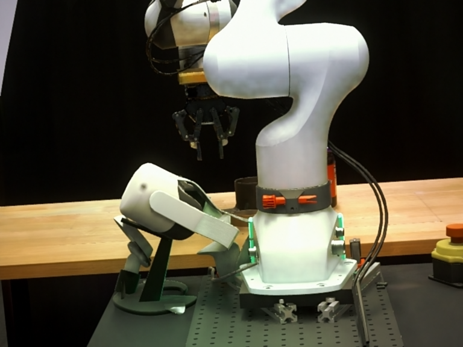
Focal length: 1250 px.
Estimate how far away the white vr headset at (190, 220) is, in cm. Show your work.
True span ≈ 9.0 cm
Edge pixels: (178, 240), (207, 195)
Apparent span = √((207 − 178)² + (240 − 195)²) = 54 px
Depth = focal length × true span / apparent span = 1250 × 9.0 / 54 = 208.3 cm
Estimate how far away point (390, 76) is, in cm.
310.2
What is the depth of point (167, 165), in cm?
314.0
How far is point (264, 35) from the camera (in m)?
1.902
